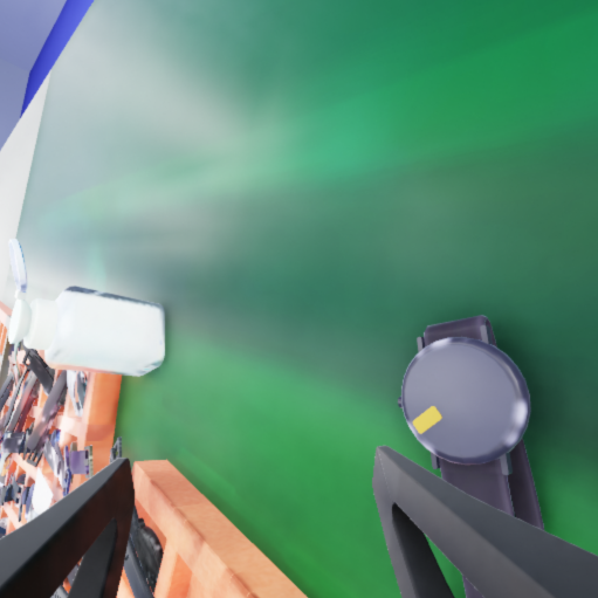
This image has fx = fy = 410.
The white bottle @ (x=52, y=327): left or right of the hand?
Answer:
left
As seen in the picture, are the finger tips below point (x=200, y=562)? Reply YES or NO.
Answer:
NO
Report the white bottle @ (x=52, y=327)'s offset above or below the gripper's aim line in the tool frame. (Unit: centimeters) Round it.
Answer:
4 centimeters down
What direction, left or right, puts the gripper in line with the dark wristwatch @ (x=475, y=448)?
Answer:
right
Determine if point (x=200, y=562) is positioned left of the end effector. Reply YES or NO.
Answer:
YES
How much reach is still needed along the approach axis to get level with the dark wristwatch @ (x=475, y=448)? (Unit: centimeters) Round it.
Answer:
~2 centimeters
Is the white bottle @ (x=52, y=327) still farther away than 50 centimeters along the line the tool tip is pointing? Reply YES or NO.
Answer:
NO
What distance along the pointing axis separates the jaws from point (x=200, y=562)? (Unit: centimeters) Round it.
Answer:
~8 centimeters
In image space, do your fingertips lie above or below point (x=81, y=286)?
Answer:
below
